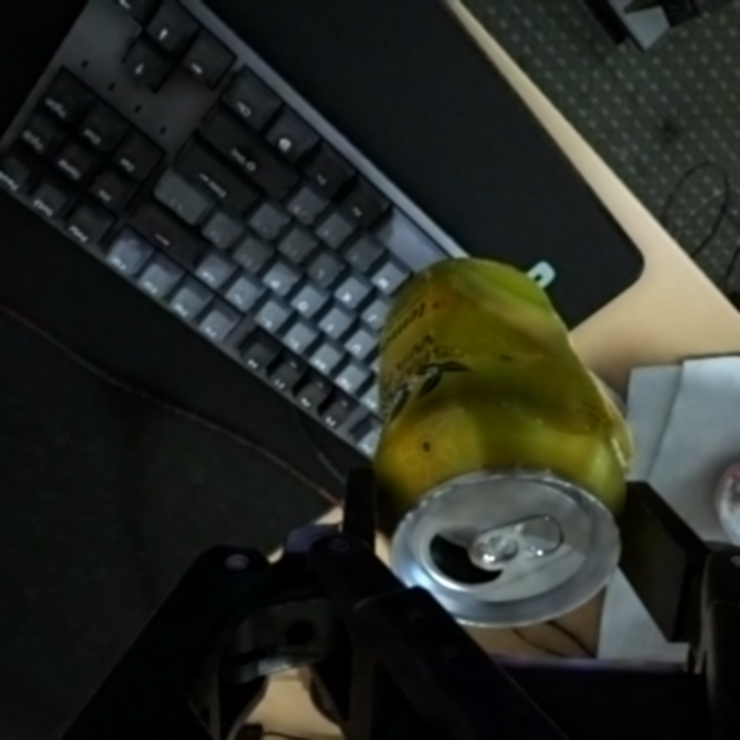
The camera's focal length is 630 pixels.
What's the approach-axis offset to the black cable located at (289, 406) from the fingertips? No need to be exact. The black cable located at (289, 406): 0.22 meters.
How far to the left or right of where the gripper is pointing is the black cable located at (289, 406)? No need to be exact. Probably 0.09 meters left.
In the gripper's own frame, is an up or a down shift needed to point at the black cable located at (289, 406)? Move the gripper down.
